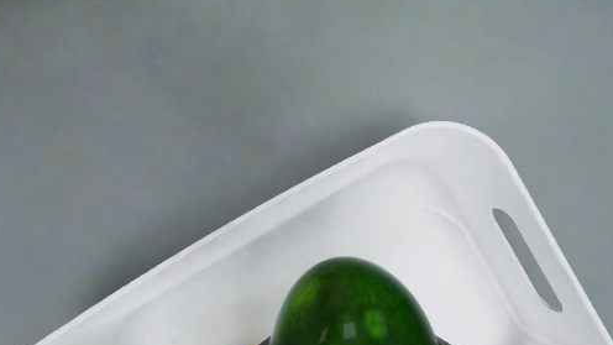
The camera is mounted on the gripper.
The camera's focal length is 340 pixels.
How much farther away does the spot at pixel (226, 87) sit than the spot at pixel (457, 135) (cm)? No need to be exact. Reply in plain English. -> Taking the spot at pixel (457, 135) as the reference, the spot at pixel (226, 87) is farther away by 9 cm.
Checking: how far is the spot at pixel (555, 76) from my camera right now (cm)? No need to be exact. Reply in plain English. -> The spot at pixel (555, 76) lies at roughly 25 cm from the camera.
Depth of the spot at pixel (570, 124) from the viewer (cm)? No need to be exact. Reply in plain English. -> The range from the camera to the spot at pixel (570, 124) is 25 cm.
Is the camera more than 20 cm away from the spot at pixel (300, 56)? -> yes
What distance separates the spot at pixel (302, 36) from the camera (cm)? No need to be exact. Reply in plain English. -> Relative to the camera, the spot at pixel (302, 36) sits at a depth of 26 cm.
Length of the straight line joining the spot at pixel (302, 36) and the spot at pixel (226, 87) (cm)? No need to be exact. Reply in plain English. -> The spot at pixel (302, 36) and the spot at pixel (226, 87) are 7 cm apart.
More than 40 cm between the camera and the spot at pixel (73, 314)? -> no
